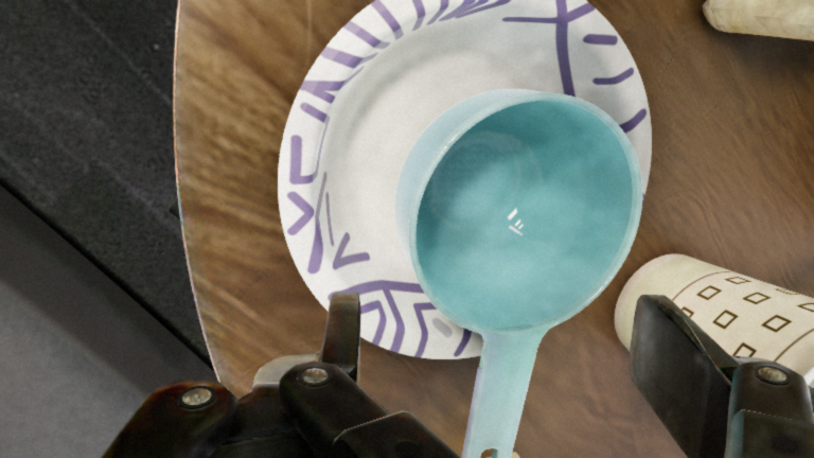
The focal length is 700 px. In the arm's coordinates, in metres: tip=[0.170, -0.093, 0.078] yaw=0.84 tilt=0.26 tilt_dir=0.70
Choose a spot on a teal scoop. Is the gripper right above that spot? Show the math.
Teal scoop: pixel (531, 224)
Spot straight below the gripper: (364, 184)
Offset right in the picture ≈ 0.071 m
Offset up in the picture ≈ -0.019 m
Picture right, in the arm's axes = (cos(yaw), sin(yaw)) = (cos(0.84), sin(0.84)) = (0.667, 0.745)
Picture up, in the arm's axes = (-sin(yaw), cos(yaw)) = (-0.745, 0.667)
Move = offset right * picture right + offset up * picture up = 0.071 * (0.667, 0.745) + (-0.019) * (-0.745, 0.667) = (0.062, 0.040) m
New position = tip + move = (0.170, -0.093) + (0.062, 0.040) = (0.232, -0.053) m
Distance to move = sqrt(0.062^2 + 0.040^2) = 0.074 m
Lined up (within 0.02 m)? 0.074 >= 0.02, so no
